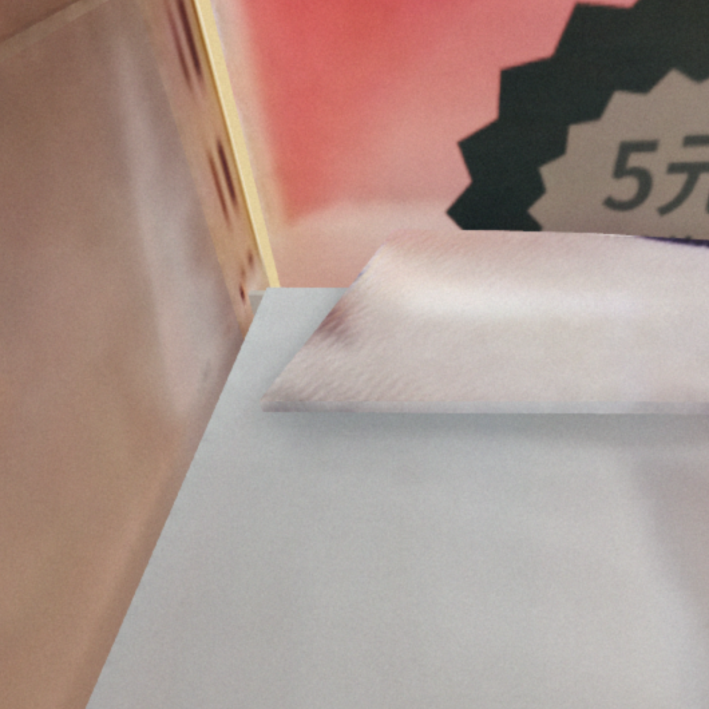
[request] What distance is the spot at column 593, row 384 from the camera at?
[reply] around 17.6 cm
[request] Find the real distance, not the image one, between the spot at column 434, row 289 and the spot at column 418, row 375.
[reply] around 4.4 cm
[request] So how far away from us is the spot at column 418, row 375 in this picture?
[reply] around 19.0 cm
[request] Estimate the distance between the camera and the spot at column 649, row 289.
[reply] around 20.3 cm
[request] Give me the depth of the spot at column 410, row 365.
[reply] around 19.4 cm
